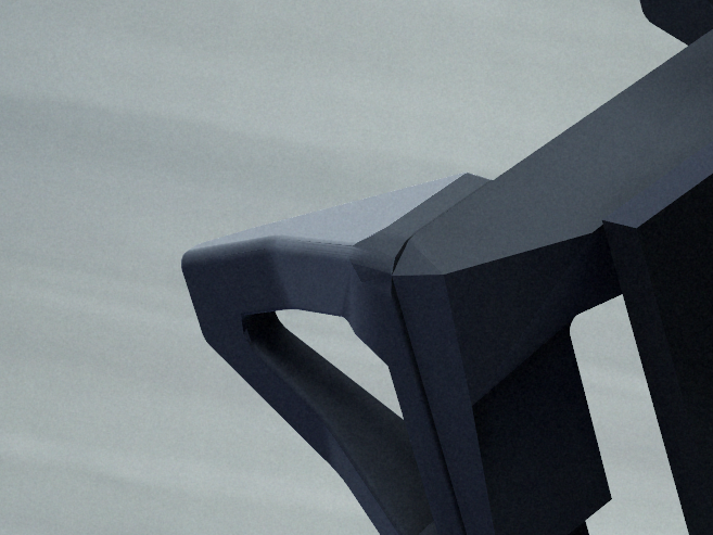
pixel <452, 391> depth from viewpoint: 55 centimeters.
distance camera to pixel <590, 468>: 56 centimeters.
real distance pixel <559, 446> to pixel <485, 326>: 3 centimeters.
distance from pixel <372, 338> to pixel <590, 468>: 3 centimeters.
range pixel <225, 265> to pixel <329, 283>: 4 centimeters.
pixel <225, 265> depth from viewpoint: 60 centimeters.
